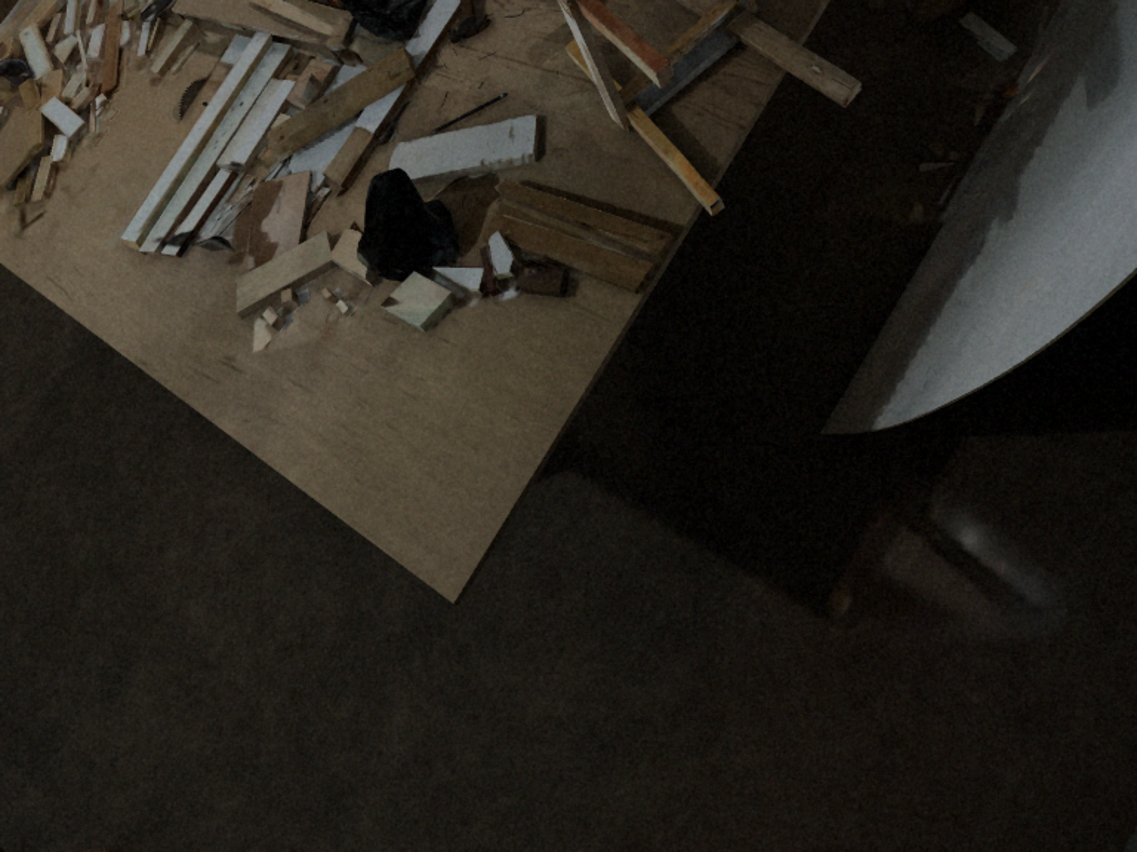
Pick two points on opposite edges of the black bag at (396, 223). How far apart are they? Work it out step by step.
Physical size ≈ 17.1 cm
Endpoints: (364, 218), (457, 235)
Size in pixels = √((457 − 364)² + (235 − 218)²) = 95 px
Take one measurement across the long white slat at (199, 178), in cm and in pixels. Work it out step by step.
Physical size ≈ 56.9 cm
Endpoints: (150, 254), (286, 44)
Size in pixels = √((286 − 150)² + (254 − 44)²) = 250 px
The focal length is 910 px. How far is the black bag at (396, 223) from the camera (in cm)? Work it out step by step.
Distance from the camera = focal length × physical size / size in pixels = 910 × 17.1 / 95 = 163.8 cm
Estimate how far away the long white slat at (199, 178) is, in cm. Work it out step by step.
Distance from the camera = focal length × physical size / size in pixels = 910 × 56.9 / 250 = 207.1 cm
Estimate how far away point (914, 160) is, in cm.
218.1
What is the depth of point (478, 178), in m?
1.74
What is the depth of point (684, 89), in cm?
161.2
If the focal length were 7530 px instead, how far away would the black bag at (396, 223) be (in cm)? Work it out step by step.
Distance from the camera = focal length × physical size / size in pixels = 7530 × 17.1 / 95 = 1355.4 cm
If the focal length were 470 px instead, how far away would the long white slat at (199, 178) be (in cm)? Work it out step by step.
Distance from the camera = focal length × physical size / size in pixels = 470 × 56.9 / 250 = 107.0 cm
